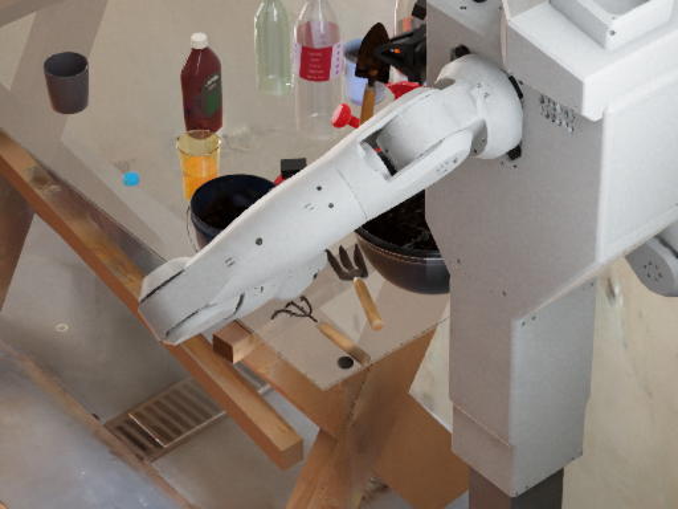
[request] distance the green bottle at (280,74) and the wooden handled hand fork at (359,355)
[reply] 0.78 metres.
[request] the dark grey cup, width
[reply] 0.08 metres.
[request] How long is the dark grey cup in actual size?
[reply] 0.12 metres.
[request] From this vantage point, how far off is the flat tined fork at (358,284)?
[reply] 4.44 metres.
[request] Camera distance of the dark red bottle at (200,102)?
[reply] 4.75 metres.
